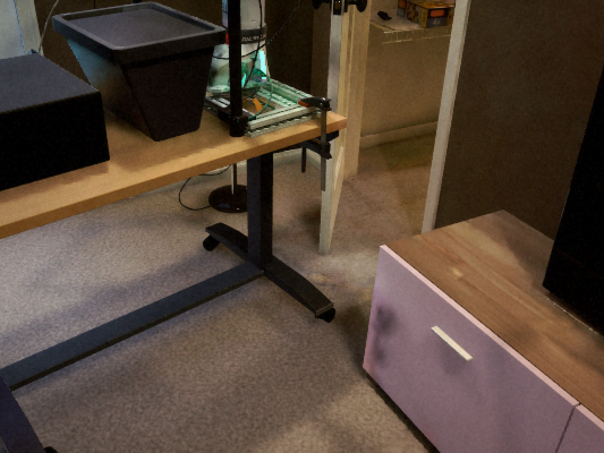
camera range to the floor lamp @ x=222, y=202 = 260 cm.
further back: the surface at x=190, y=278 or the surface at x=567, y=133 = The surface at x=190, y=278.
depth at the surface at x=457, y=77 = 203 cm.
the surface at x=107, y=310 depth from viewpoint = 205 cm.
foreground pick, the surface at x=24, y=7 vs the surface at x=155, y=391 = The surface at x=155, y=391.
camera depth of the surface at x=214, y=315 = 204 cm.
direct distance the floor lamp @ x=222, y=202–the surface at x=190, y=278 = 48 cm.
